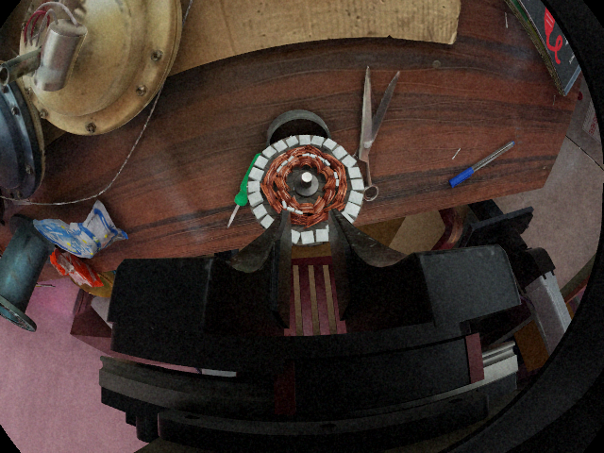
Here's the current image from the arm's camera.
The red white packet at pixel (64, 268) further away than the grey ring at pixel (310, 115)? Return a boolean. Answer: true
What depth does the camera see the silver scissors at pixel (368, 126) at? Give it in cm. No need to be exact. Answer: 26
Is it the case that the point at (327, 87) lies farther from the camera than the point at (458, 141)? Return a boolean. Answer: false
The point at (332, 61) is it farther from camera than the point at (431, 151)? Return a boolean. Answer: false
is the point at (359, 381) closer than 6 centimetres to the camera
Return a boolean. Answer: true
